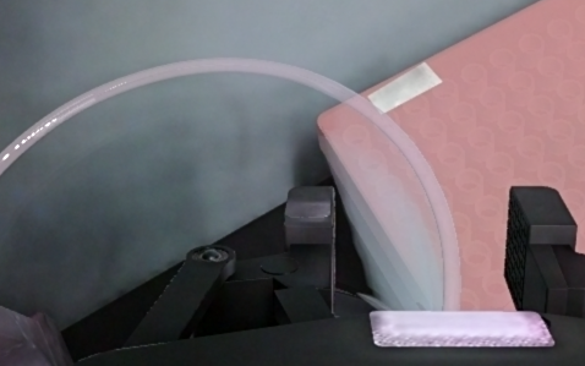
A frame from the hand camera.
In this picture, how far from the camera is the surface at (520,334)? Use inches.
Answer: 4.1 inches, roughly.
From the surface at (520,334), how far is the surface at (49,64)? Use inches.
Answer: Approximately 5.3 inches.
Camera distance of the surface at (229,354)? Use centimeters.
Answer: Depth: 10.3 centimeters.
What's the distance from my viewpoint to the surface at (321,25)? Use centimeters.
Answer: It's about 23.9 centimeters away.
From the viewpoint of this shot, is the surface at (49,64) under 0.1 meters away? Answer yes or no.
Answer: no
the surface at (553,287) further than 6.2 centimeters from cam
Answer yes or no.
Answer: yes
